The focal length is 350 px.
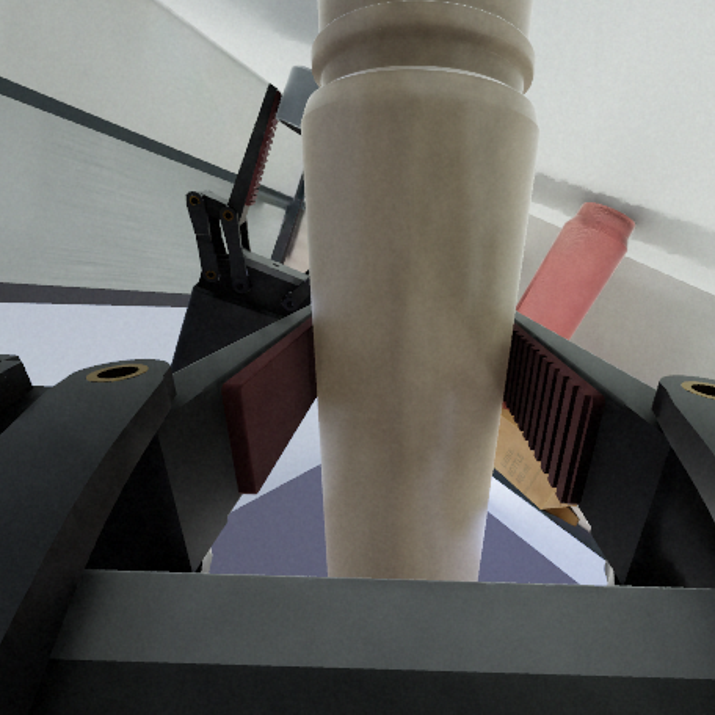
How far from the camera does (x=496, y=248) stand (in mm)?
70

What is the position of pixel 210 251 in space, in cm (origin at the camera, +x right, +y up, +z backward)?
(-9.2, 7.0, -25.2)

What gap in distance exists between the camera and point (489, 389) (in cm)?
8.2

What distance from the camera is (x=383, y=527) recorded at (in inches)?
3.60

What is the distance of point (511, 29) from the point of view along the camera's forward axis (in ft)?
0.199

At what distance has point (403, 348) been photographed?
74 mm

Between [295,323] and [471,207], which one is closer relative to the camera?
[471,207]

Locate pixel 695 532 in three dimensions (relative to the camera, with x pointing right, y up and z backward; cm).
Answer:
(4.3, -2.2, -3.6)

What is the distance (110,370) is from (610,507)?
71 millimetres

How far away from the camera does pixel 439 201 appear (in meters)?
0.064

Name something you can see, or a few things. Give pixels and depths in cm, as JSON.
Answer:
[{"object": "beige bottle", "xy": [439, 60], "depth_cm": 6.2}, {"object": "pink bottle", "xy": [606, 235], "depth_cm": 25.1}]

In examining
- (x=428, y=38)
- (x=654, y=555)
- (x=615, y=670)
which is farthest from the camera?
(x=428, y=38)

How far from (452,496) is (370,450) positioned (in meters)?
0.026

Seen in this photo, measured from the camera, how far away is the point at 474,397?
80 millimetres

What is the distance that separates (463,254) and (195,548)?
2.62 inches

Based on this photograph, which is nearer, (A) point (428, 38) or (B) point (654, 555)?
(B) point (654, 555)

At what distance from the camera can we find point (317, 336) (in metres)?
0.091

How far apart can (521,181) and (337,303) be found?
0.154 feet
